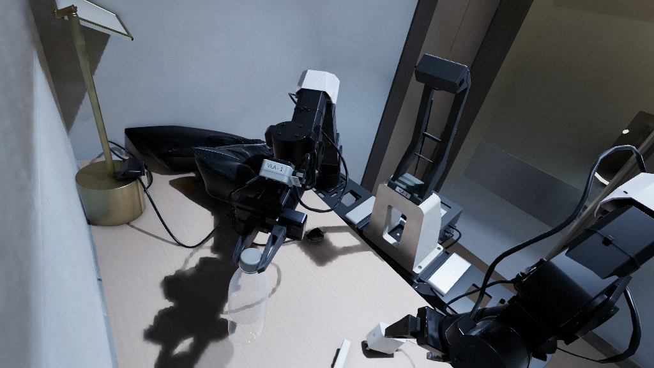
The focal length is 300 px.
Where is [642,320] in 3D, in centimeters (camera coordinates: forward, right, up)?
(142.2, 150.0, -64.9)

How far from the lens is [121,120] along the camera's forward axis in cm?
84.5

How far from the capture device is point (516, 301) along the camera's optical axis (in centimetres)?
31.2

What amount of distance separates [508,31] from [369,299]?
1.699 meters

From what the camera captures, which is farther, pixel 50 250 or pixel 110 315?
pixel 110 315

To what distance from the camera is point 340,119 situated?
1.374 m

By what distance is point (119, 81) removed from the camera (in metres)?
0.793

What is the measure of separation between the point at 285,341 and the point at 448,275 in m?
0.468

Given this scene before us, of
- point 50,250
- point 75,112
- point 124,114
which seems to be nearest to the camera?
point 50,250

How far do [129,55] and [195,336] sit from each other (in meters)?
0.711

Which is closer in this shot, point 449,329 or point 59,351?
point 59,351

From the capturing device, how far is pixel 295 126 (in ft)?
1.484

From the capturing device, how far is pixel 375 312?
0.620m

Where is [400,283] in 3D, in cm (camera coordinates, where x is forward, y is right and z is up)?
(69.9, 17.3, -23.2)

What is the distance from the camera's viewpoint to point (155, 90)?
85.6 centimetres

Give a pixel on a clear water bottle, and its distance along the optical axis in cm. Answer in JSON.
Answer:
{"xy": [244, 329], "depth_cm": 44.3}

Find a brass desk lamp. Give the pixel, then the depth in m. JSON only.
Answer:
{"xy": [106, 191], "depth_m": 0.618}

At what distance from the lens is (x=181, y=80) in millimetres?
882

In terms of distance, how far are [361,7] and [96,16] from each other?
85.2 centimetres
